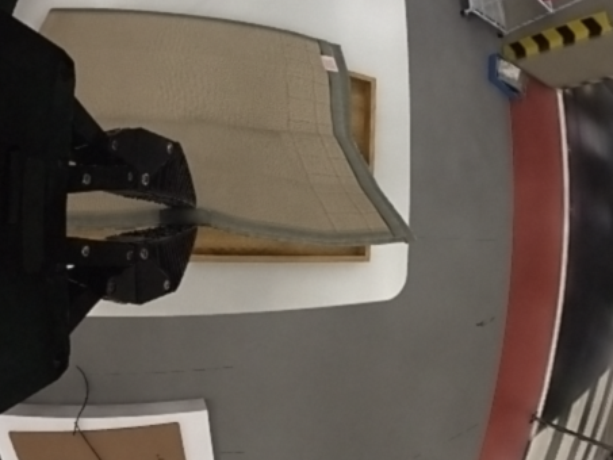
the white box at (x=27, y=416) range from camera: 80 cm
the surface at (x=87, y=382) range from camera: 97 cm
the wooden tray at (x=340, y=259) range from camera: 44 cm
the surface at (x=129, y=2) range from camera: 34 cm
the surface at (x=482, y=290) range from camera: 175 cm
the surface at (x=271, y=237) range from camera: 24 cm
